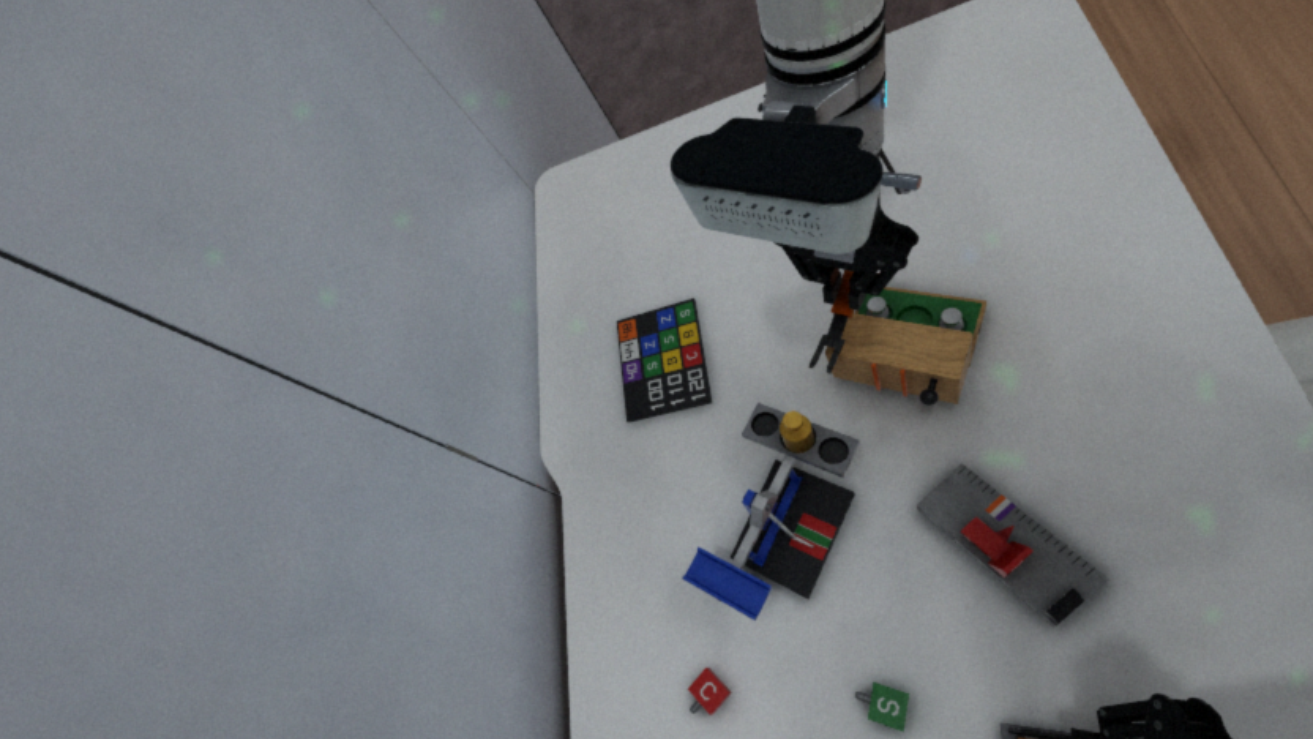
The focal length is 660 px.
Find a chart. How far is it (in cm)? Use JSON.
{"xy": [665, 387], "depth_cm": 67.0}
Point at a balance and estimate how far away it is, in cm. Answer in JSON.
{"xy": [786, 504], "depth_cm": 56.6}
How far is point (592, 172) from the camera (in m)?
0.839
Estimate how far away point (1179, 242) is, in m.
0.517
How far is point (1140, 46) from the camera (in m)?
1.314
